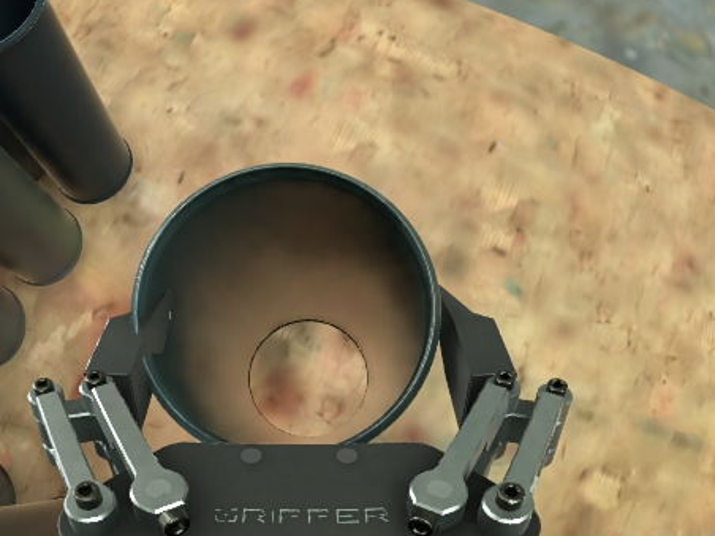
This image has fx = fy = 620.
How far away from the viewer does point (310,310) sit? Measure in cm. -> approximately 40.3 centimetres
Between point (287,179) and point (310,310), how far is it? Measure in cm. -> approximately 22.0 centimetres
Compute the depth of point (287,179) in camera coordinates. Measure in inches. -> approximately 7.5 inches
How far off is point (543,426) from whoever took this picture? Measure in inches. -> approximately 5.0 inches
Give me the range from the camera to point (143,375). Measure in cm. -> approximately 16.2 centimetres
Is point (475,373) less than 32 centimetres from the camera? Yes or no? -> yes
